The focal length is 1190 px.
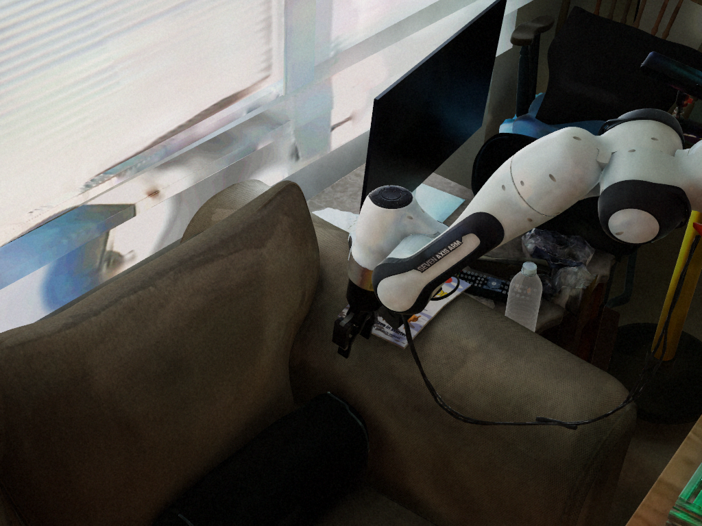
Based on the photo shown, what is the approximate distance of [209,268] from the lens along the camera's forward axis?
2.094 metres

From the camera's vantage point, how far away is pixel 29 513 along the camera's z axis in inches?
76.96

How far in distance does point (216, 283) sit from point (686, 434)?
1.547 m

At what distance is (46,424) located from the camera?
6.256ft

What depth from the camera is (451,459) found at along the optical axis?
215.8 centimetres

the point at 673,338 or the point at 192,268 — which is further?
the point at 673,338

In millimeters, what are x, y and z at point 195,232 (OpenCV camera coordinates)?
(-321, -63, 2457)

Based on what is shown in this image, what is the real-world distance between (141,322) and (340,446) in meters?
0.439

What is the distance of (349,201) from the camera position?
108.21 inches

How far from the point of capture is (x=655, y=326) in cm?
323.7

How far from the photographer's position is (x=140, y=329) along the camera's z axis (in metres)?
2.003

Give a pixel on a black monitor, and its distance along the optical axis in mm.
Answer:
[397,132], 2390 mm

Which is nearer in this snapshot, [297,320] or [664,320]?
[297,320]

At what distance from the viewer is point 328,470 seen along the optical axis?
7.062 feet

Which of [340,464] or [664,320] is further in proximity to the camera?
[664,320]

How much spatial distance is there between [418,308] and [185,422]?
48.3 centimetres

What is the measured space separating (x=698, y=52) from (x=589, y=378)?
1.243 meters

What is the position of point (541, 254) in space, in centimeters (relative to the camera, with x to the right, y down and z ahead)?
(40.9, -1.8, 254.6)
